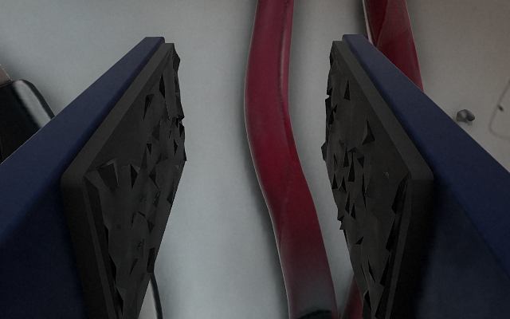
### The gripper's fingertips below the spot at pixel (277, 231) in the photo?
Nope.

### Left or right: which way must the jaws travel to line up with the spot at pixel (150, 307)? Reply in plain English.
With respect to the fingers, the spot at pixel (150, 307) is located on the left.

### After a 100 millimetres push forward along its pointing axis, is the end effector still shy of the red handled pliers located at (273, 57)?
Nope.

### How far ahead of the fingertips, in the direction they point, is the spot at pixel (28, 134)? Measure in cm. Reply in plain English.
The remaining forward travel before the fingers are even with the spot at pixel (28, 134) is 3.0 centimetres.

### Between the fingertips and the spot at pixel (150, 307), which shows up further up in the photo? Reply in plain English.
The fingertips are further up in the photo.

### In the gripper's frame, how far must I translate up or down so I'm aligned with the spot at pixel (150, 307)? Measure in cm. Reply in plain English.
In the gripper's own frame, the vertical correction needed to align with the spot at pixel (150, 307) is 6.2 centimetres down.

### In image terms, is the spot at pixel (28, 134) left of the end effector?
Yep.

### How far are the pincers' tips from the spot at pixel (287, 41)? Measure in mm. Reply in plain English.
The Euclidean distance from the gripper fingertips to the spot at pixel (287, 41) is 59 millimetres.

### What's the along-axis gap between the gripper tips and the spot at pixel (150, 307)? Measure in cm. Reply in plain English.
Ignoring sideways offset, the spot at pixel (150, 307) is ahead of the fingertips along the tool axis by 0.5 centimetres.

